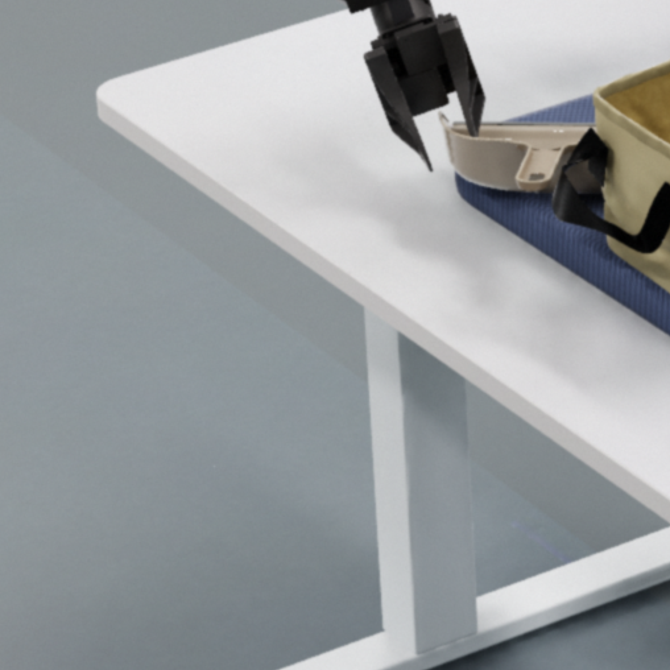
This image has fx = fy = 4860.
i need the depth for point 596,413
[m]
Answer:
4.19 metres.
Find the depth of point 78,409. [m]
Answer:
5.76 metres.
How far is point 443,606 from me, looking through this camera (m)?
Answer:
5.16 metres.
Which one is more distant from the lens: point 635,288 or point 475,488?
Answer:
Point 475,488.
Distance of point 368,472 from the lens (m)?
Answer:
5.59 metres.
How far is point 33,594 from where the picture was taken (m)?
Answer:
5.39 metres.
